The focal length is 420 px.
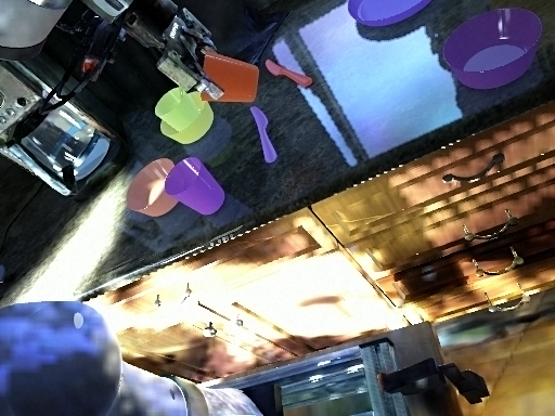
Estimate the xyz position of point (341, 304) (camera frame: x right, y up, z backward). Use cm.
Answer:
(15.9, -23.9, -102.8)

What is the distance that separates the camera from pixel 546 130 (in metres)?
0.62

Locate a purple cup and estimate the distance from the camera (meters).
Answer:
(202, 198), 0.691 meters

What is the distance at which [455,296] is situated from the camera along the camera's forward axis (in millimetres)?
1076

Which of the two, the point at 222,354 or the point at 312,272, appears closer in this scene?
the point at 312,272

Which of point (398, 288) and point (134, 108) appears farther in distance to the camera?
point (134, 108)

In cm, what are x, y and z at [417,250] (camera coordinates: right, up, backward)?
(29.0, -8.8, -86.1)

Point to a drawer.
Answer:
(476, 265)

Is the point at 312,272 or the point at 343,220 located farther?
the point at 312,272

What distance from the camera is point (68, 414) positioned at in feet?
0.88

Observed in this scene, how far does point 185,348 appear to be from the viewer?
1.13 meters

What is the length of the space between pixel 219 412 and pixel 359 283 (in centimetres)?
52.2

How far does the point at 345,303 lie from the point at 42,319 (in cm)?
82.7

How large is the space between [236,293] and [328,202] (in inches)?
13.16

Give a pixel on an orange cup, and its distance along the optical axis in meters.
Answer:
(233,76), 0.640 meters

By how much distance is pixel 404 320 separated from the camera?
117.6cm

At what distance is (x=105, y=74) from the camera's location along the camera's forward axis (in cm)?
109.0

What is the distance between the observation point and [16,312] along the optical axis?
0.952 ft

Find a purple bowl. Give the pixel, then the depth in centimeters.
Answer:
(479,60), 61.0 centimeters

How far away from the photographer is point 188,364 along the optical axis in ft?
4.09

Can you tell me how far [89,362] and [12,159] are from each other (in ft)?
2.64
